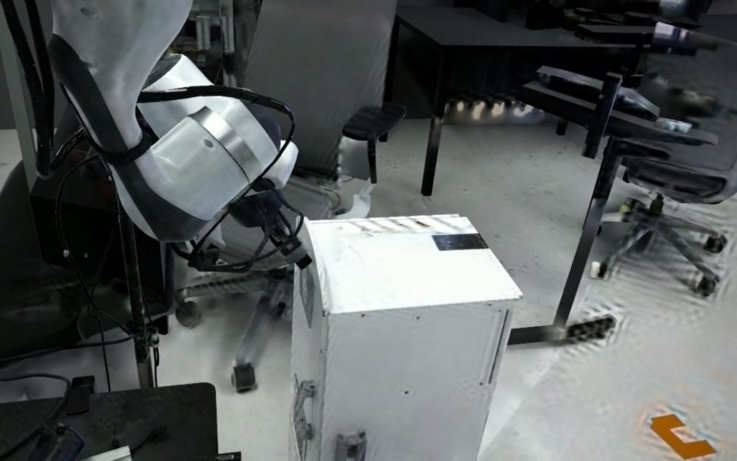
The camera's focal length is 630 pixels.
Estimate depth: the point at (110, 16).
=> 45.6 cm
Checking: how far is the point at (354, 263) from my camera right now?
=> 99.1 cm
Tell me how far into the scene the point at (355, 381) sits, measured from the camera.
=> 95.5 cm
